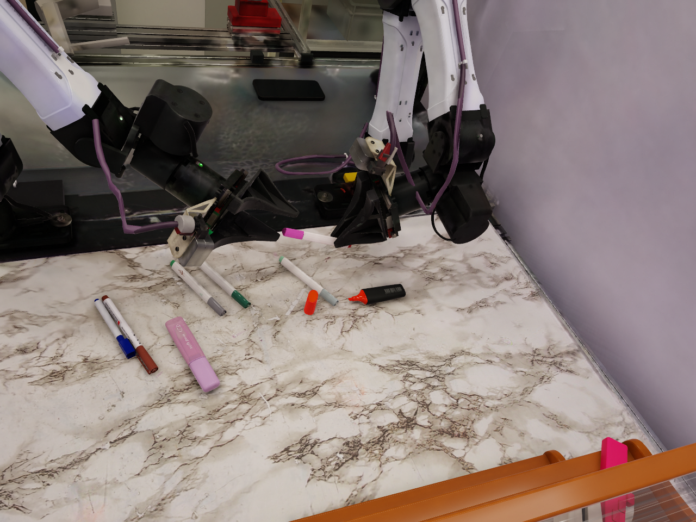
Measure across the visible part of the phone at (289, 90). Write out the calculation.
Actual size ~ 16.2 cm
Edges: (254, 89), (322, 91)
Apparent size = sqrt((322 - 254)**2 + (91 - 89)**2) = 68 px
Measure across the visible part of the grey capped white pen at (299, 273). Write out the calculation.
Actual size ~ 9.2 cm
Edges: (279, 257), (321, 291)
Apparent size = sqrt((321 - 279)**2 + (291 - 257)**2) = 54 px
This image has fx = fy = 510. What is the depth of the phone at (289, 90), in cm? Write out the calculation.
Distance from the camera = focal length * actual size / apparent size = 510 * 16.2 / 68 = 121.5 cm
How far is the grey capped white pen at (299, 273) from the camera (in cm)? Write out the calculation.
Distance from the camera = focal length * actual size / apparent size = 510 * 9.2 / 54 = 86.9 cm
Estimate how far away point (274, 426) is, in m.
0.667
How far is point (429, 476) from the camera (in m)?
0.668
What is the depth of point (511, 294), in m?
0.922
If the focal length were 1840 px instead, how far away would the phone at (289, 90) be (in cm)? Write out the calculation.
Distance from the camera = focal length * actual size / apparent size = 1840 * 16.2 / 68 = 438.4 cm
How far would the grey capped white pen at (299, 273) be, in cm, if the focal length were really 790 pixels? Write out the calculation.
Distance from the camera = focal length * actual size / apparent size = 790 * 9.2 / 54 = 134.6 cm
